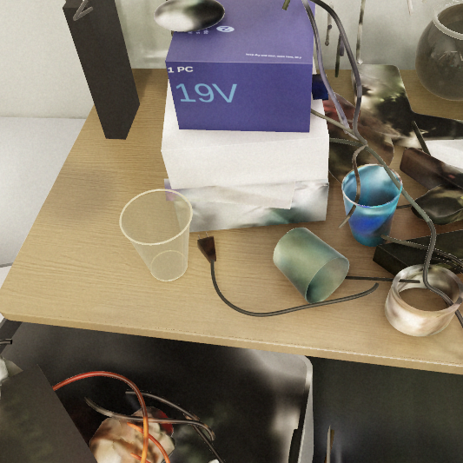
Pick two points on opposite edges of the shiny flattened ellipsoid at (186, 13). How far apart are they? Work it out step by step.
Physical size ~ 9.3 cm
Edge pixels: (153, 13), (224, 13)
Apparent size = 224 - 153 = 71 px
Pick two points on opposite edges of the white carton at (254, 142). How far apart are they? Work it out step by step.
Physical size ~ 22.9 cm
Edge pixels: (162, 134), (328, 150)
Apparent size = sqrt((328 - 162)**2 + (150 - 134)**2) = 167 px
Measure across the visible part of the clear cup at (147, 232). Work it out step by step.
Physical size ~ 8.9 cm
Edge pixels: (121, 230), (188, 237)
Apparent size = sqrt((188 - 121)**2 + (237 - 230)**2) = 67 px
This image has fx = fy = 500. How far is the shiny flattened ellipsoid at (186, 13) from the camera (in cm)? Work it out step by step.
Distance = focal length * physical size / apparent size = 500 * 9.3 / 71 = 65.5 cm
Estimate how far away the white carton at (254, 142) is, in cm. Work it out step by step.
Distance = focal length * physical size / apparent size = 500 * 22.9 / 167 = 68.6 cm
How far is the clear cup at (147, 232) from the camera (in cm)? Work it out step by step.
Distance = focal length * physical size / apparent size = 500 * 8.9 / 67 = 66.4 cm
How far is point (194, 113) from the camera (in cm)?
67.9
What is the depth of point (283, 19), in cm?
64.6
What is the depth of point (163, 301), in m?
0.715
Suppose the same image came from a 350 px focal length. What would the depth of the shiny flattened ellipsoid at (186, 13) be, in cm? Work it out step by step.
Distance = focal length * physical size / apparent size = 350 * 9.3 / 71 = 45.8 cm
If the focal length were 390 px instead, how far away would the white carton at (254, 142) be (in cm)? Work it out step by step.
Distance = focal length * physical size / apparent size = 390 * 22.9 / 167 = 53.5 cm
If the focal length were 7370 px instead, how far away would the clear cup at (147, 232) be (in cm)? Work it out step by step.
Distance = focal length * physical size / apparent size = 7370 * 8.9 / 67 = 979.0 cm
